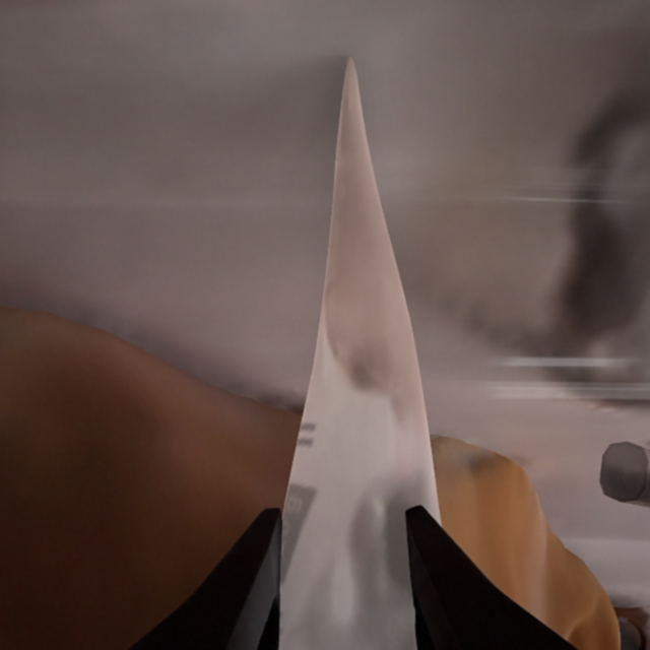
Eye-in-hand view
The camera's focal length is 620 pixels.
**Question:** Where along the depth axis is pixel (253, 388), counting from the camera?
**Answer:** ~18.6 centimetres.

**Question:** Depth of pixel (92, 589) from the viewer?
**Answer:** ~10.1 centimetres.

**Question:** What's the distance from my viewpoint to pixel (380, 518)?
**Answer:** ~10.1 centimetres.

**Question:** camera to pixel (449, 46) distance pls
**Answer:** ~13.9 centimetres.

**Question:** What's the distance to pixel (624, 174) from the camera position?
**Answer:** ~17.1 centimetres.

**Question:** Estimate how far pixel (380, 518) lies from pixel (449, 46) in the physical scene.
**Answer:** ~10.4 centimetres.

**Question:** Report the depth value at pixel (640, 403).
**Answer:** ~18.1 centimetres.

